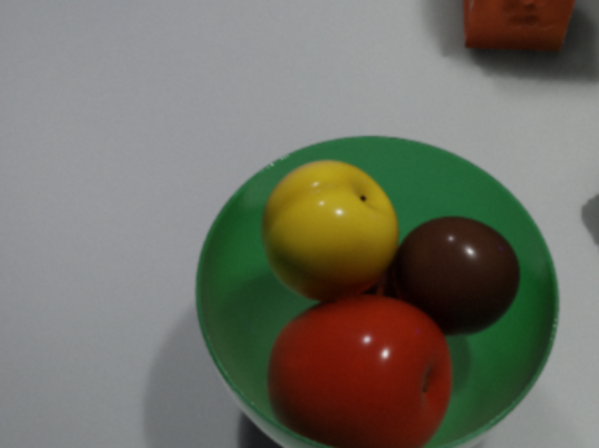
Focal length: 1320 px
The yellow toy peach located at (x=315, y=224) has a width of 0.059 m.
